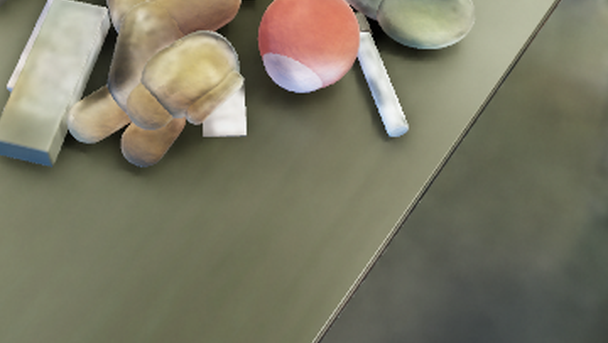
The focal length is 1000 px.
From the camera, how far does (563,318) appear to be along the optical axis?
145.4 cm

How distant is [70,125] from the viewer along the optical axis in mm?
696

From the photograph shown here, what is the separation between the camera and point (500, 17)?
2.590ft

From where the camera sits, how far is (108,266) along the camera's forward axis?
0.670 m

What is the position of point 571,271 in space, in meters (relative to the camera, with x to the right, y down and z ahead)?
(0.396, 0.147, 1.491)

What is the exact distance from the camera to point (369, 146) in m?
0.726

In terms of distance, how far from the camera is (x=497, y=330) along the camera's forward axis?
4.723ft

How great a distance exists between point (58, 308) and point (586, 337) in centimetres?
98.2

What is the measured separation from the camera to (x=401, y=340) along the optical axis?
142.4 cm

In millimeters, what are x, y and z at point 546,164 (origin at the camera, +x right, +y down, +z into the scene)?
(379, -10, 1579)

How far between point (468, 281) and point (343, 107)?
0.791 m

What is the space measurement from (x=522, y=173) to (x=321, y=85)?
0.915 m

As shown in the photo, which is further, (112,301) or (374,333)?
(374,333)

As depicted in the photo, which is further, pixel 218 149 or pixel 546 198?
pixel 546 198

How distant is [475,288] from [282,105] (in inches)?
31.80

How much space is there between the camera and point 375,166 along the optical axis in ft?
2.356

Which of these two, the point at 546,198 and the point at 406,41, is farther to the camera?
the point at 546,198

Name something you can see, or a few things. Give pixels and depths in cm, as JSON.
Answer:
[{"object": "brown plush toy", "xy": [184, 68], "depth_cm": 66.6}, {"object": "white marker", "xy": [385, 105], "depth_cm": 72.6}, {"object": "grey block", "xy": [71, 65], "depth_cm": 72.1}]
